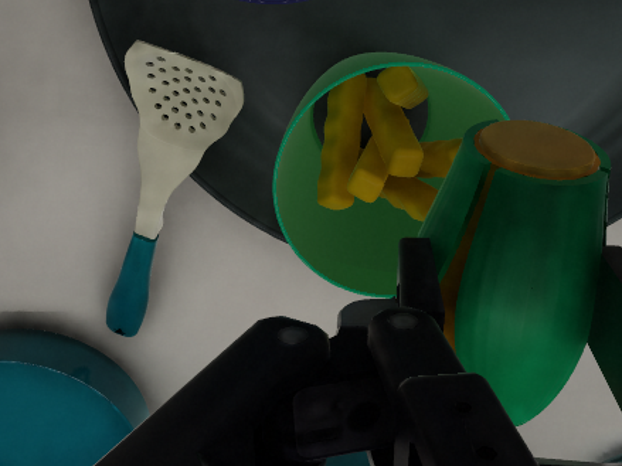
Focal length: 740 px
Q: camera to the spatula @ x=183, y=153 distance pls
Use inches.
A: 10.4 inches
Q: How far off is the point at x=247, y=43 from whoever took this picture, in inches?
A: 11.0 inches
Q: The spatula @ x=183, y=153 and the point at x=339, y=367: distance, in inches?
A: 6.4 inches
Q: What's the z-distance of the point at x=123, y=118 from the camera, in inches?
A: 11.8 inches
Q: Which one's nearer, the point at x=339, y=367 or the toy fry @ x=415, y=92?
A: the point at x=339, y=367
